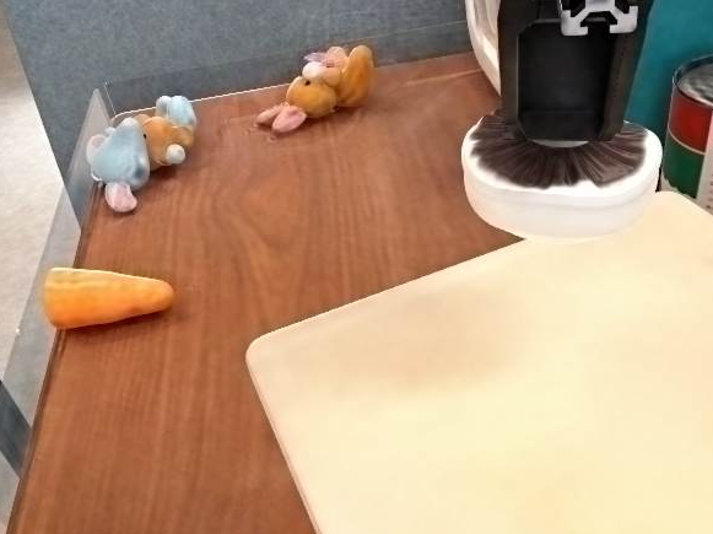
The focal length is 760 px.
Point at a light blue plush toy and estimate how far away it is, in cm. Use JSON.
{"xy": [108, 157], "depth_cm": 47.9}
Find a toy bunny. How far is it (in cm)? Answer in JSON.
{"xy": [312, 86], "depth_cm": 53.0}
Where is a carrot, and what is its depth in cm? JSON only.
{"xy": [85, 291], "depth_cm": 37.3}
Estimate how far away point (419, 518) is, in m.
0.164
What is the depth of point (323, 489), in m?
0.173
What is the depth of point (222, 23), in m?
0.607
